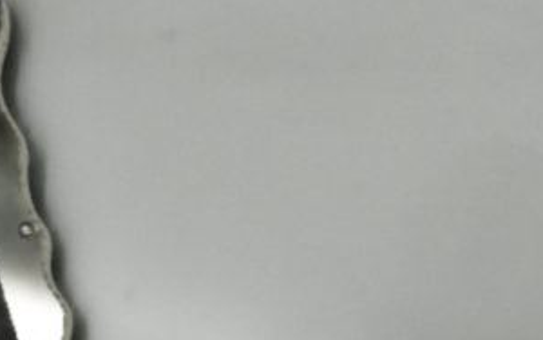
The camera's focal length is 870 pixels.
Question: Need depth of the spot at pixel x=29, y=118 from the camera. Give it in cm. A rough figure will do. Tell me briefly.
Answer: It's 21 centimetres away.

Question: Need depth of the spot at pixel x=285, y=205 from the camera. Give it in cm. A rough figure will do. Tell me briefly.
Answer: It's 20 centimetres away.

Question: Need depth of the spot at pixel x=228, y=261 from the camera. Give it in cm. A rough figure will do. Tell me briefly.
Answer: It's 19 centimetres away.

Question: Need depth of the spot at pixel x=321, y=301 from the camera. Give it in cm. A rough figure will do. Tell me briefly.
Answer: It's 19 centimetres away.

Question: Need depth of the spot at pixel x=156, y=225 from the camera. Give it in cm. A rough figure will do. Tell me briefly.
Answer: It's 20 centimetres away.

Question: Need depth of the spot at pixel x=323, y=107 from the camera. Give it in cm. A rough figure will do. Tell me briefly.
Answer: It's 20 centimetres away.

